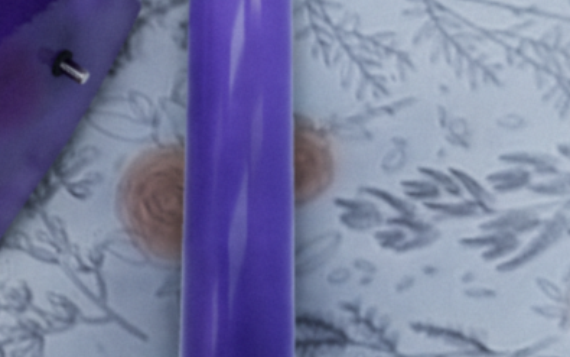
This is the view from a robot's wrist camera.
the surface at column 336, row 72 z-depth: 23 centimetres
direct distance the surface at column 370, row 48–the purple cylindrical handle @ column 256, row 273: 9 centimetres
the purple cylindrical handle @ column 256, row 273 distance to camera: 19 centimetres
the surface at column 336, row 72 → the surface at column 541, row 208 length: 8 centimetres
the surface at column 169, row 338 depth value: 23 centimetres
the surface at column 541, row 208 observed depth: 23 centimetres
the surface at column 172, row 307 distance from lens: 23 centimetres
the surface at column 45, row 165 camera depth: 21 centimetres
